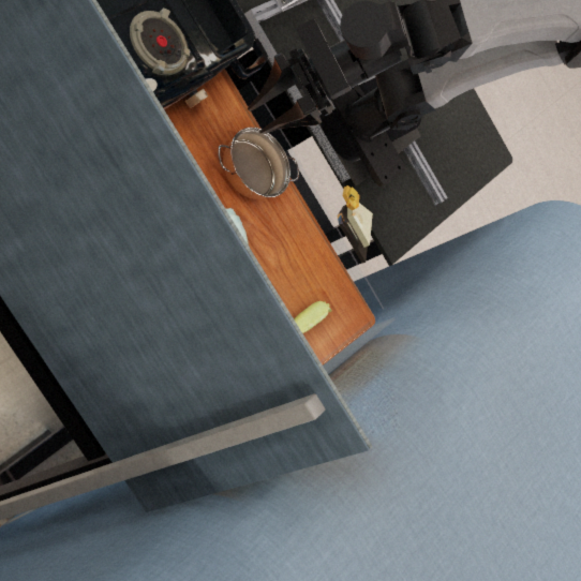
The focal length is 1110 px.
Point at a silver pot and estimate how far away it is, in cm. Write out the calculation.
Location: (261, 154)
Endpoints: (233, 138), (281, 193)
Apparent span = sqrt((281 - 233)^2 + (193 - 138)^2) = 73 px
True span: about 9.7 cm
Depth = focal length * true span / apparent span = 1110 * 9.7 / 73 = 147.5 cm
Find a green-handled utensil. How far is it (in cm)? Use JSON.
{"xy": [319, 311], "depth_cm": 150.2}
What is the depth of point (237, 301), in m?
1.091
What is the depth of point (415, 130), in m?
1.823
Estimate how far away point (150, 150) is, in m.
1.055
